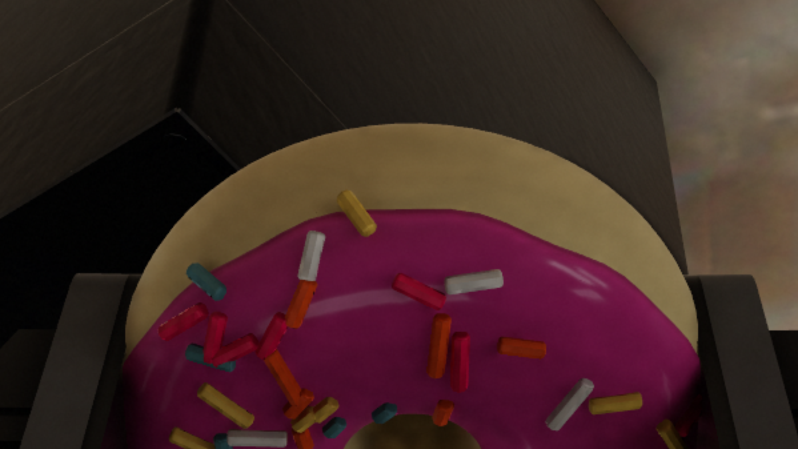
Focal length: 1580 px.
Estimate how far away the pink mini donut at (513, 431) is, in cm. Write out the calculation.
Physical size ≈ 5.0 cm
Opposite edges: (122, 391), (700, 391)
Size in the image = 700 - 122 = 578 px
Depth = focal length * physical size / size in the image = 1580 * 5.0 / 578 = 13.7 cm
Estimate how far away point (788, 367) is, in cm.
14.2
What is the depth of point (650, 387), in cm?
13.3
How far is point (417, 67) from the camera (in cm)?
25.8
